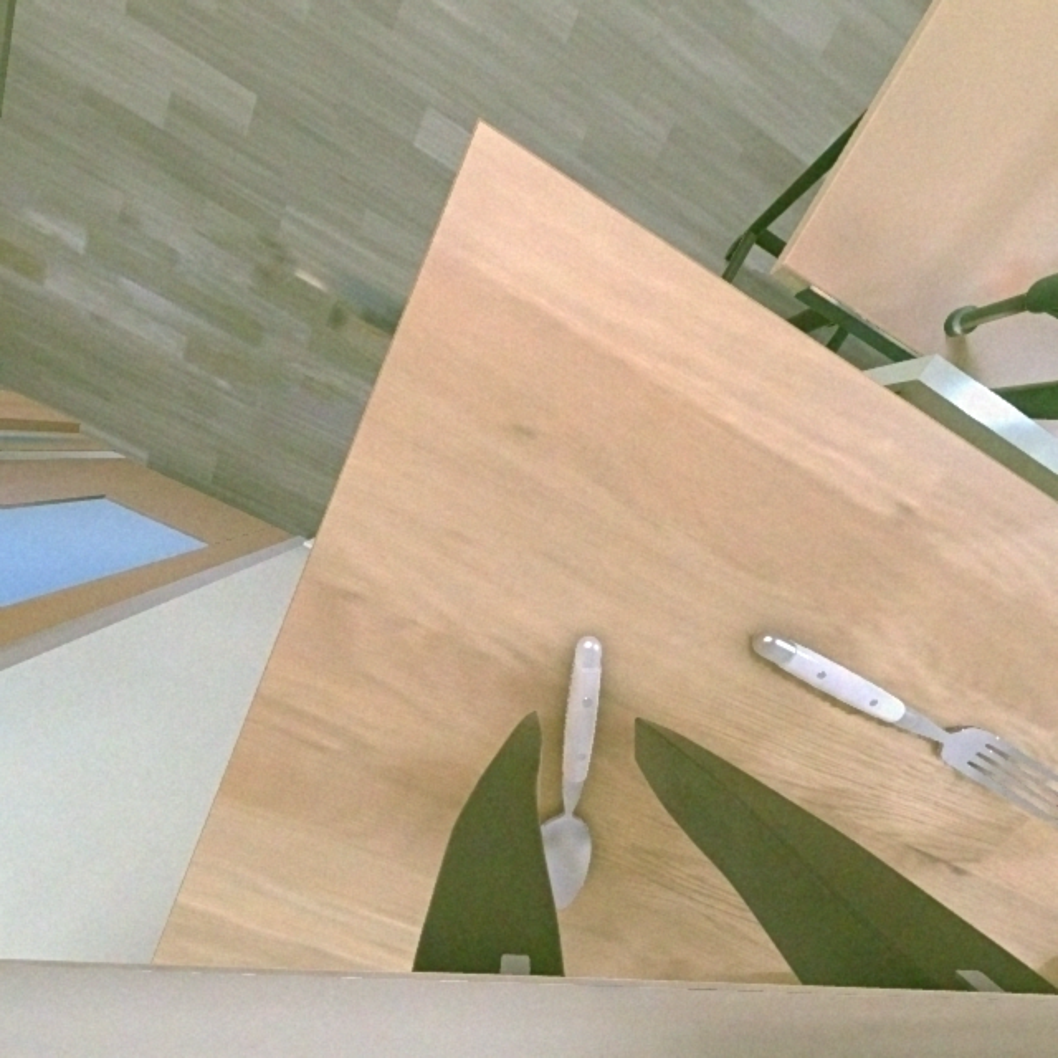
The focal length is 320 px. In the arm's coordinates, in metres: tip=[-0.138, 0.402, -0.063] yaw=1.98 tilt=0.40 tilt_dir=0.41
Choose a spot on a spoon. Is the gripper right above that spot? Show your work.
Spoon: at (567, 845)
Where the gripper would land: (577, 692)
Offset right in the picture ≈ 0.009 m (measured parallel to the ground, though from here the point appears left of the landing spot)
Offset up in the picture ≈ -0.117 m
Picture right, in the arm's axes = (cos(yaw), sin(yaw)) = (cos(1.98), sin(1.98)) = (-0.398, 0.917)
Picture up, in the arm's axes = (-sin(yaw), cos(yaw)) = (-0.917, -0.398)
Move = offset right × picture right + offset up × picture up = 0.009 × (-0.398, 0.917) + (-0.117) × (-0.917, -0.398) = (0.104, 0.055) m
Target = tip + move = (-0.138, 0.402) + (0.104, 0.055) = (-0.034, 0.457) m
Distance to move = √(0.104² + 0.055²) = 0.118 m
Lined up (within 0.02 m)? 0.118 ≥ 0.02, so no
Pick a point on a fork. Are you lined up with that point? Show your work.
Fork: at (814, 665)
Where the gripper would land: (577, 692)
Offset right in the picture ≈ 0.115 m
Offset up in the picture ≈ 0.021 m
Picture right, in the arm's axes = (cos(yaw), sin(yaw)) = (cos(1.98), sin(1.98)) = (-0.398, 0.917)
Picture up, in the arm's axes = (-sin(yaw), cos(yaw)) = (-0.917, -0.398)
Move = offset right × picture right + offset up × picture up = 0.115 × (-0.398, 0.917) + 0.021 × (-0.917, -0.398) = (-0.065, 0.097) m
Target = tip + move = (-0.138, 0.402) + (-0.065, 0.097) = (-0.203, 0.499) m
Distance to move = √((-0.065)² + 0.097²) = 0.117 m
Lined up (within 0.02 m)? 0.117 ≥ 0.02, so no
